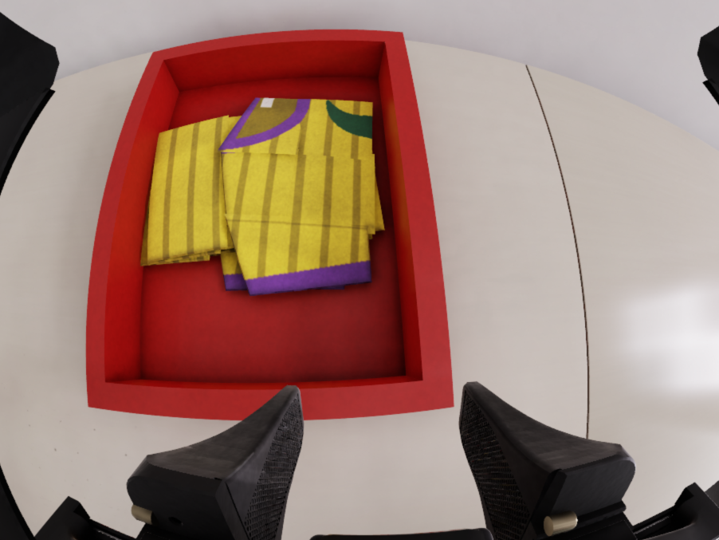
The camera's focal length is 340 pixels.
**Question:** Which sits further from the lens, the spot at (322,78) or the spot at (120,196)?
**Answer:** the spot at (322,78)

**Question:** Distance of the spot at (131,250) from the lens? No need to be exact.
**Answer:** about 26 cm

**Question:** depth of the spot at (477,108)
No need to be exact.
**Answer:** about 36 cm

**Question:** What depth does the camera see the spot at (427,500) at? No need to be exact.
**Answer:** about 25 cm

**Question:** Tell me which of the spot at (420,72) and the spot at (200,475) sits nearer to the lens.
**Answer:** the spot at (200,475)

